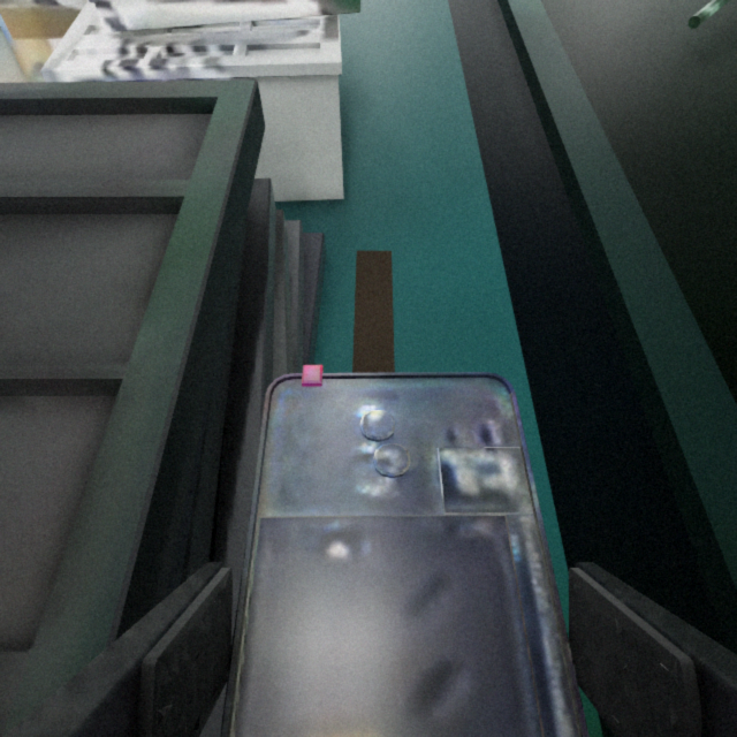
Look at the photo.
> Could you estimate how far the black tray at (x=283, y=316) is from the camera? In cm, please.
40.2 cm
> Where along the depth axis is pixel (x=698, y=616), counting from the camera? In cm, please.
36.8 cm
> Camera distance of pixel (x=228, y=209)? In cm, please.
27.1 cm
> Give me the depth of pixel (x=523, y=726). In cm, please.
10.8 cm
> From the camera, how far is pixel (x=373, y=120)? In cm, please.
76.9 cm
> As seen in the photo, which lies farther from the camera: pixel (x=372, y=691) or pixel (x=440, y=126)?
pixel (x=440, y=126)
